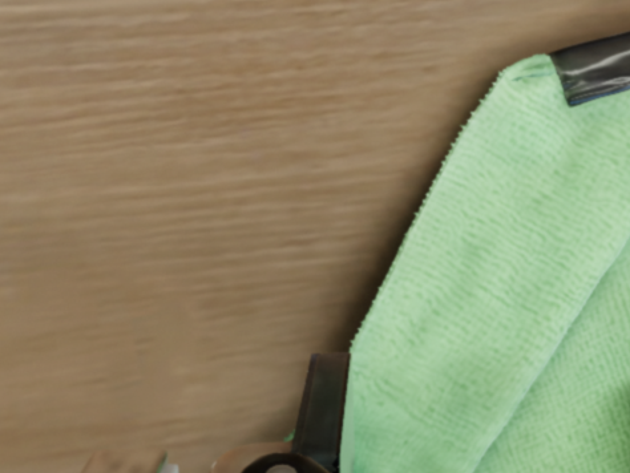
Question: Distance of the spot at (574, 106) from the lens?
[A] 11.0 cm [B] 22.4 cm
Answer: B

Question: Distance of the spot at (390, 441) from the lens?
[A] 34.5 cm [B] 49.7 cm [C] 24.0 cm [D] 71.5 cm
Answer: C

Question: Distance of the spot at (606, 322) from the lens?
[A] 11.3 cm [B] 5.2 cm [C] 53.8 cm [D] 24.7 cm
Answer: D

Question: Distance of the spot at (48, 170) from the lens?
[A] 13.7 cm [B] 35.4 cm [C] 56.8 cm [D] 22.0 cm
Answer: D

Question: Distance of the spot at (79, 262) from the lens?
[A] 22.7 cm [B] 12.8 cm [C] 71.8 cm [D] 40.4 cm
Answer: A

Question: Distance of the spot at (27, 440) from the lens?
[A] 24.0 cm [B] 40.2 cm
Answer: A

